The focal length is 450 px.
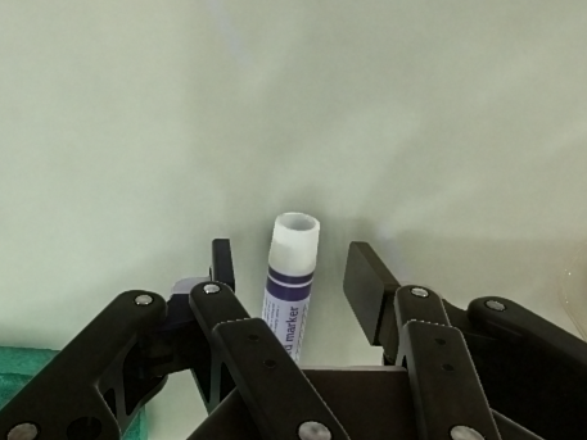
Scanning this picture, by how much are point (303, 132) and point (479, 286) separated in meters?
0.105

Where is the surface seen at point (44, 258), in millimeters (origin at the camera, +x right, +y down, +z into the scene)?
(-104, 16, 167)

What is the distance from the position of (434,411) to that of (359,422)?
1.3 cm

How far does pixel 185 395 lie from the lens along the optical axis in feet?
0.703

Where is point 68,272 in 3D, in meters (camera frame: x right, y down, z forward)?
(-0.095, 0.022, 0.172)

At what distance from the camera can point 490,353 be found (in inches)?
5.04

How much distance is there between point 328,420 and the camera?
0.076m

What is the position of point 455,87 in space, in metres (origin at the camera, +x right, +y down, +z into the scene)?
(0.051, -0.044, 0.165)

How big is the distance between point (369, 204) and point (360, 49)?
0.186 ft

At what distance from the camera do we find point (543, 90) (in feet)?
0.563

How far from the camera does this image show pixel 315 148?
166 millimetres

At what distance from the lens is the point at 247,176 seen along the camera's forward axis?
16.7cm

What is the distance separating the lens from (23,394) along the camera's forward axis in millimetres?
75

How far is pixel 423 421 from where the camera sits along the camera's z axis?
0.082 m

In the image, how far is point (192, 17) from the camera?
13.9 cm
